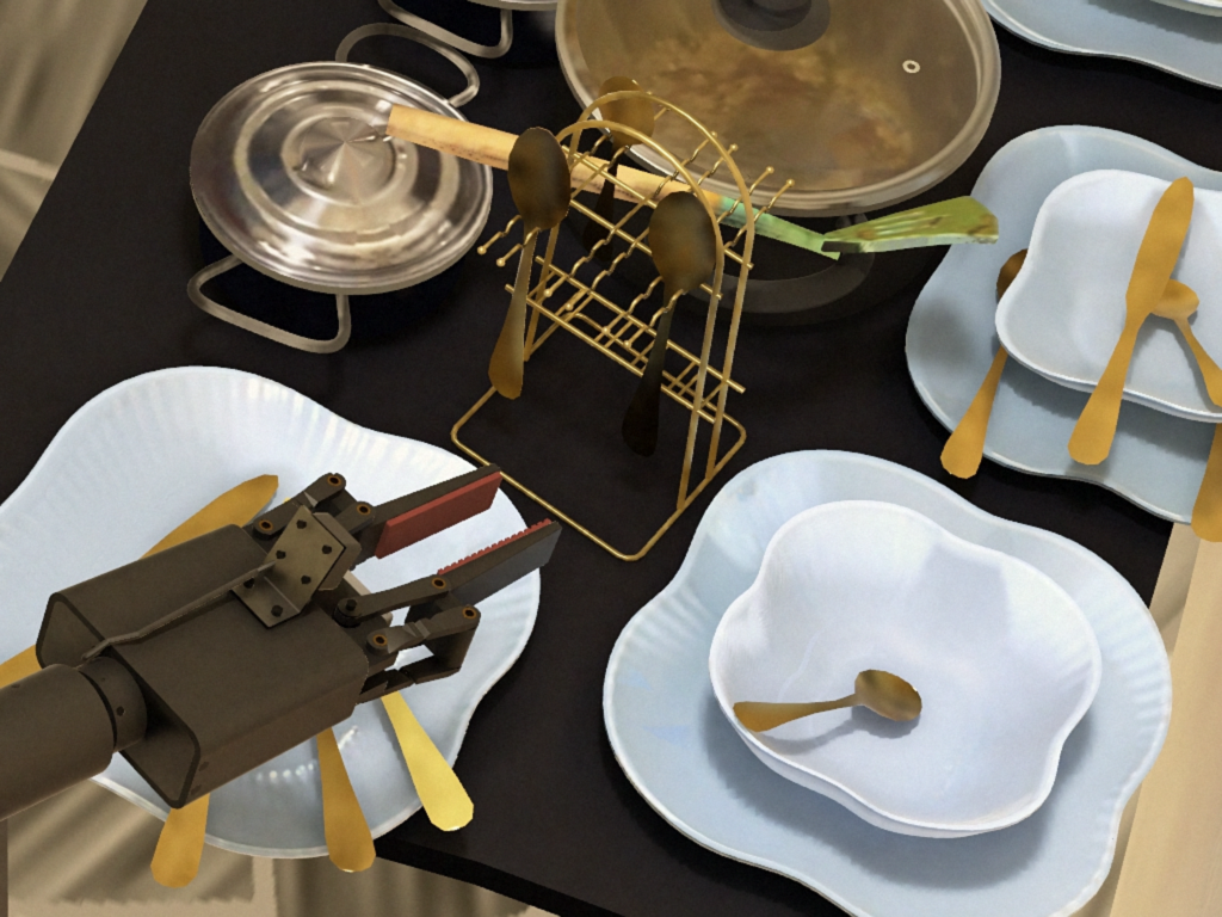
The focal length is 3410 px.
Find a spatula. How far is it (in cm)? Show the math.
Position in the image: (881, 237)
Opposite edges: (773, 238), (997, 219)
Size in pixels = sqrt((997 - 773)**2 + (238 - 219)**2) = 225 px
Actual size ~ 11.0 cm
Distance = focal length * actual size / size in pixels = 3410 * 11.0 / 225 = 166.7 cm
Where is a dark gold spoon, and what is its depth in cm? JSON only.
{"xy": [682, 216], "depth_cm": 154.0}
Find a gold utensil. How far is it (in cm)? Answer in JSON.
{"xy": [955, 454], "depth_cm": 170.7}
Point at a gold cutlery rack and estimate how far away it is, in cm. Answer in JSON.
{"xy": [699, 377], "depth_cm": 161.3}
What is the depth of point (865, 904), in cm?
154.5
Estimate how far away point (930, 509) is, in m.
1.690
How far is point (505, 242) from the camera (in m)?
1.785
